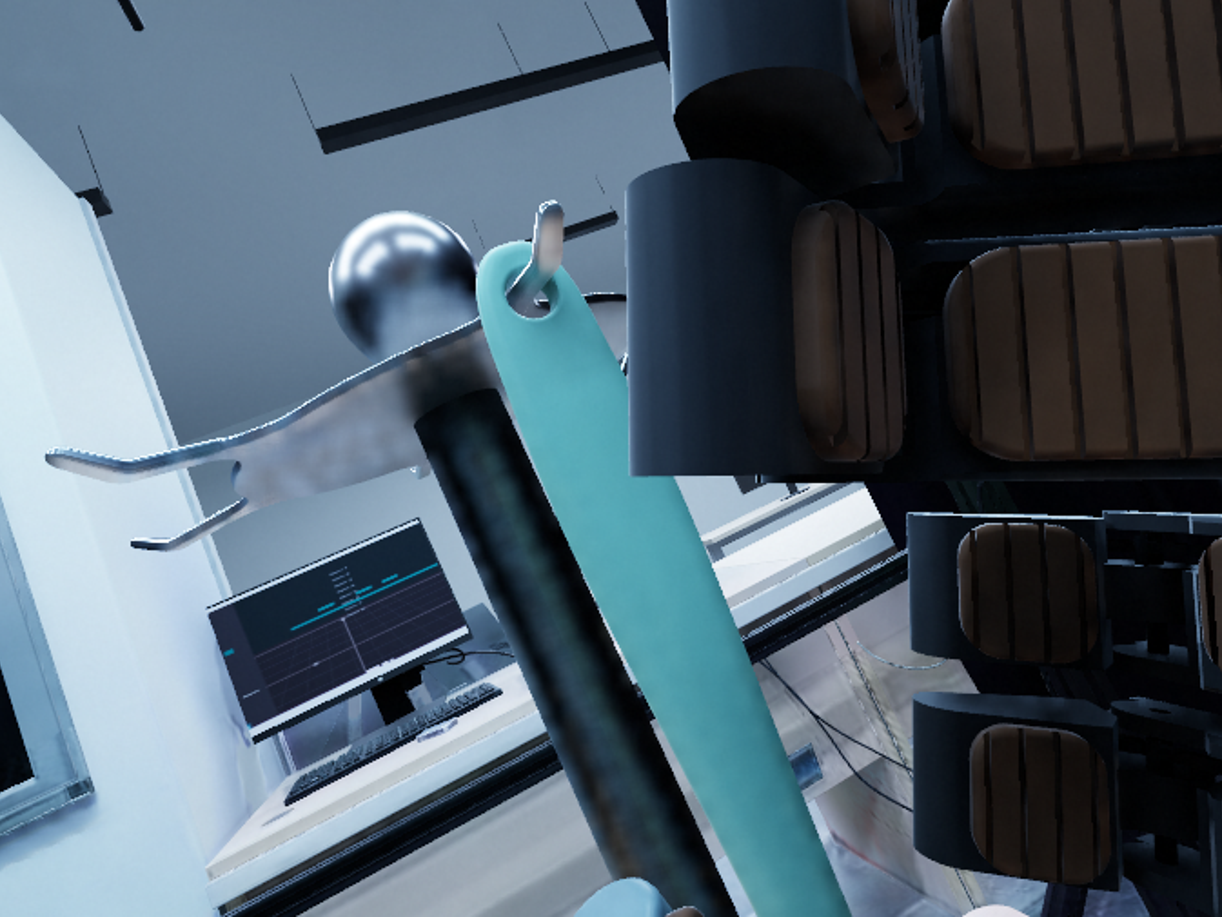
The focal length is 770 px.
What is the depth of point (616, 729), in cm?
13.8
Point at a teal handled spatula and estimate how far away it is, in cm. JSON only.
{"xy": [543, 384], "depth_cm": 10.4}
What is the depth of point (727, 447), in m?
0.05
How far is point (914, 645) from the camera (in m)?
0.11
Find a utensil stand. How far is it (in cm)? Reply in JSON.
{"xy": [425, 360], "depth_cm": 11.7}
